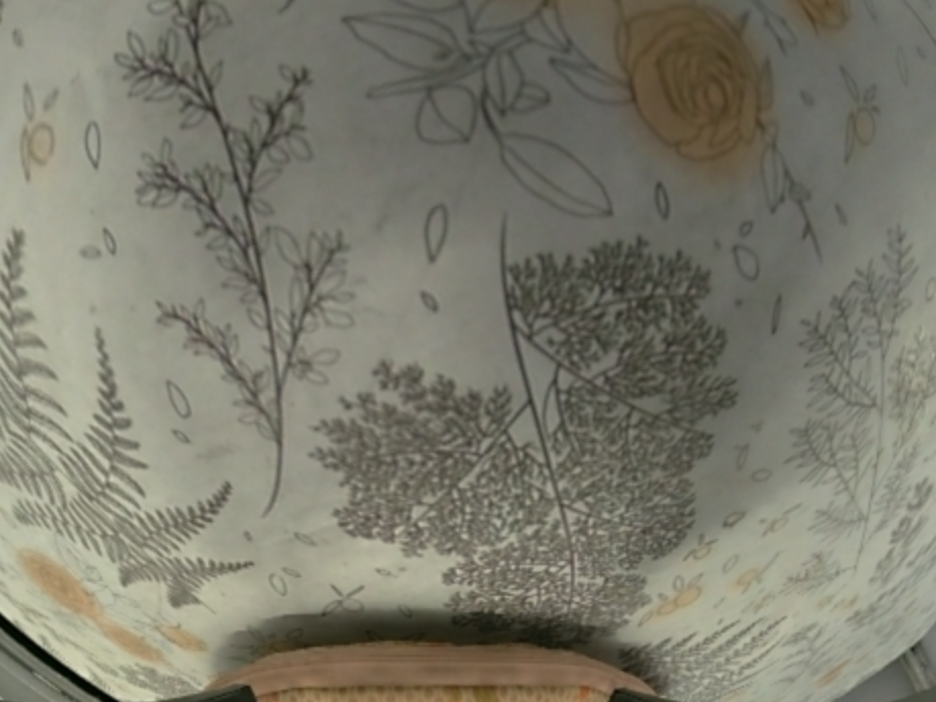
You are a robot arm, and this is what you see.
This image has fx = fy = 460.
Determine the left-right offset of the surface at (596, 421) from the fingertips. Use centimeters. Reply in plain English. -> The lateral shift required before the jaws line up with the surface at (596, 421) is 3.2 centimeters right.
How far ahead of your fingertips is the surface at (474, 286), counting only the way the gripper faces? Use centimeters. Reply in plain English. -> The surface at (474, 286) lies ahead of the gripper tips, along the gripper axis, by 0.7 centimeters.
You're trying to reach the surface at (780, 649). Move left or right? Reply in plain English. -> To line up with the surface at (780, 649), the gripper must shift right.
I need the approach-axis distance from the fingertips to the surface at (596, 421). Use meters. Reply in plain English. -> Counting only the direction the gripper points, the surface at (596, 421) is ahead of the jaw tips by 0.014 meters.
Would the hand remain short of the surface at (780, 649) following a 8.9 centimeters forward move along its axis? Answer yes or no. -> no
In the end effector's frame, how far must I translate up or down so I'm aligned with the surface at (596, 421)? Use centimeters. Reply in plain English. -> The gripper's vertical error to the surface at (596, 421), expressed in its own frame, is 6.4 centimeters up.
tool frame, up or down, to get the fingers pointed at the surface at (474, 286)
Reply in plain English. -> In the tool frame, pointing straight at the surface at (474, 286) requires the gripper to move up.
